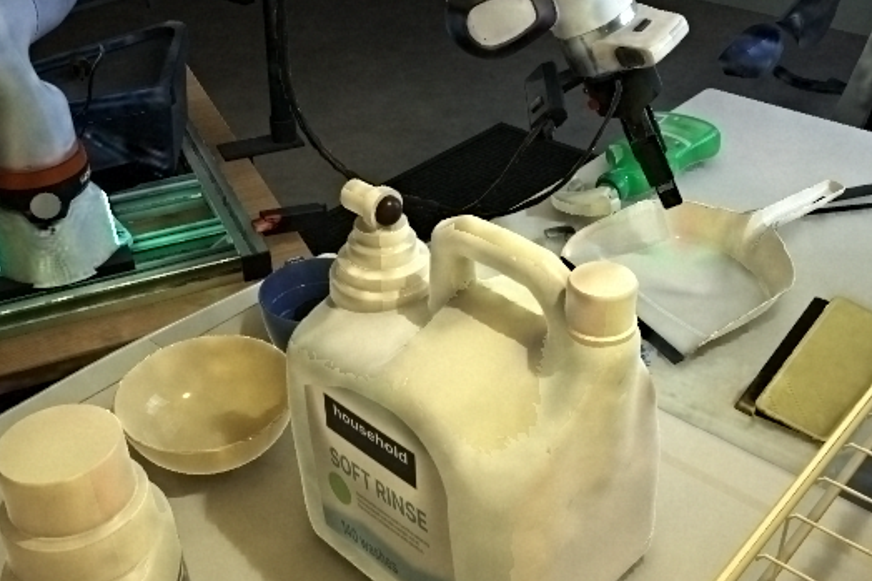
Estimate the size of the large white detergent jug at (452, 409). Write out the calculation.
Real span ≈ 26.7 cm
Edges: (324, 298), (632, 564)
Span in the image = sqrt((632 - 324)^2 + (564 - 298)^2) = 407 px
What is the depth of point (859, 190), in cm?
130.0
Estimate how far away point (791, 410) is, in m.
0.95
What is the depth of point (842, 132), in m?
1.48
